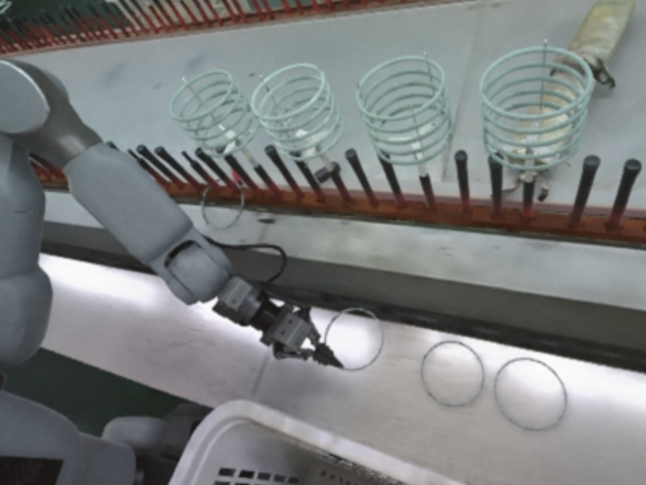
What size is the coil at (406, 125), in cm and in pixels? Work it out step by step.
Real size: about 13.6 cm
Edges: (395, 58), (413, 164)
Size in pixels = sqrt((413 - 395)^2 + (164 - 58)^2) = 108 px
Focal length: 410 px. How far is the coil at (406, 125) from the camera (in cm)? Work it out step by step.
Distance from the camera = focal length * real size / size in pixels = 410 * 13.6 / 108 = 51.6 cm
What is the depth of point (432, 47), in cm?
97.4
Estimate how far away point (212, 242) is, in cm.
67.0
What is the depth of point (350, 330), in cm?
83.8
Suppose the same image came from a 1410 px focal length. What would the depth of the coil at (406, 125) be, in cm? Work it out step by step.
Distance from the camera = focal length * real size / size in pixels = 1410 * 13.6 / 108 = 177.6 cm
